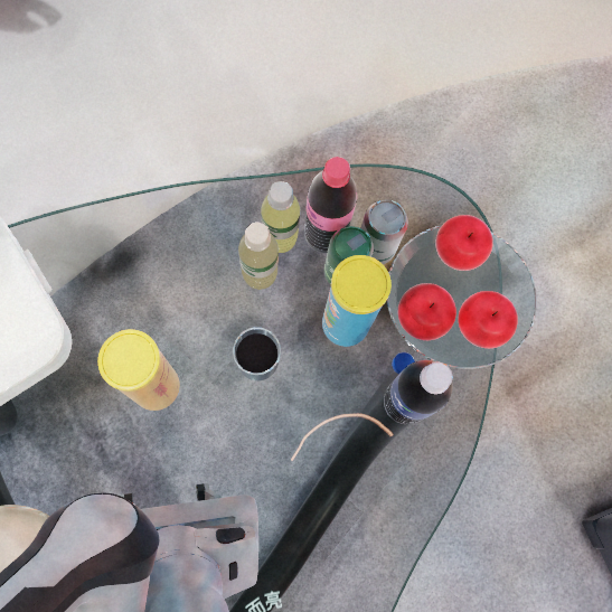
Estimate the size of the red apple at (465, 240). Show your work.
Actual span ≈ 7.5 cm
Endpoints: (444, 262), (484, 222)
Apparent span = sqrt((484 - 444)^2 + (262 - 222)^2) = 57 px
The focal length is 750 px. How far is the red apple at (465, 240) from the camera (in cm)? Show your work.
Distance = focal length * actual span / apparent span = 750 * 7.5 / 57 = 98.7 cm
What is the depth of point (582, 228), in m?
1.494
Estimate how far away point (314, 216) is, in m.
0.950
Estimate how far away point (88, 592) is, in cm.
59.4
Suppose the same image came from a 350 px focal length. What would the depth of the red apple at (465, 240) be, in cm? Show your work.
Distance = focal length * actual span / apparent span = 350 * 7.5 / 57 = 46.1 cm
